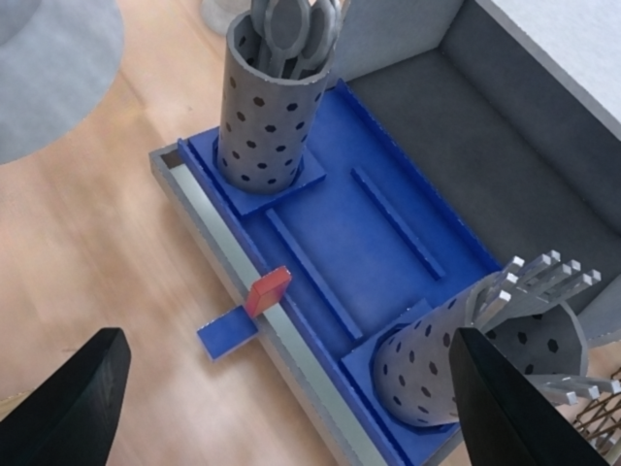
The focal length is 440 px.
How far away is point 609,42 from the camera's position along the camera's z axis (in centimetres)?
23.5

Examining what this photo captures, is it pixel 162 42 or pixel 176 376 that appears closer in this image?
pixel 176 376

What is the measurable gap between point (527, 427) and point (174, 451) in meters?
0.268

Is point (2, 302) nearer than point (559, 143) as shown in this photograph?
Yes

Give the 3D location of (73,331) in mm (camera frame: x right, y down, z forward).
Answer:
(-163, 68, 301)

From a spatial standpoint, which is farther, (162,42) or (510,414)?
(162,42)

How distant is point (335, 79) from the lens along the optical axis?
1.242ft

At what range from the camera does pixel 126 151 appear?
37.4 centimetres

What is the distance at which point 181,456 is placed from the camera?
0.282 meters

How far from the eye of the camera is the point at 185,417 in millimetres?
293

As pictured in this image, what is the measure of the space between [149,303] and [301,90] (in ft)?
0.634

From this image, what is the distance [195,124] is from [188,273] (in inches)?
5.74

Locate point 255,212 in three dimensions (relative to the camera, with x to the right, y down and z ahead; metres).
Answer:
(-0.038, -0.014, 0.302)

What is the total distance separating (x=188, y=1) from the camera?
1.555 feet

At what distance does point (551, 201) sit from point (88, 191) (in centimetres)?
39.0

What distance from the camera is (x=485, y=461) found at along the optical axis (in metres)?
0.082

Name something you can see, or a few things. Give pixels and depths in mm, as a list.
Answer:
- spoon (323, 7): 217 mm
- fork (521, 306): 196 mm
- wire basket (611, 456): 216 mm

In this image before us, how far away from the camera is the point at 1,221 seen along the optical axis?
0.323 m
